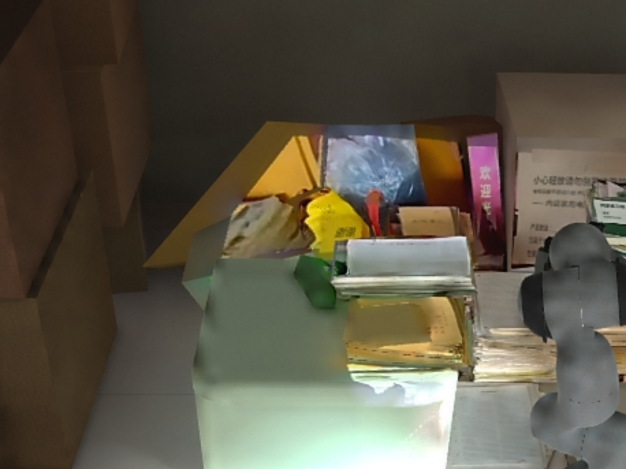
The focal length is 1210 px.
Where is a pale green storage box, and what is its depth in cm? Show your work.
Position in the image: (290, 384)
Opposite edges: (191, 372), (457, 372)
Apparent size = 457 - 191 = 266 px
Real size ≈ 53.3 cm
Depth = focal length × real size / apparent size = 1210 × 53.3 / 266 = 242.5 cm
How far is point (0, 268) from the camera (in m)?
2.336
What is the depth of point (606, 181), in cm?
297.5
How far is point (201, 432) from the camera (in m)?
2.545
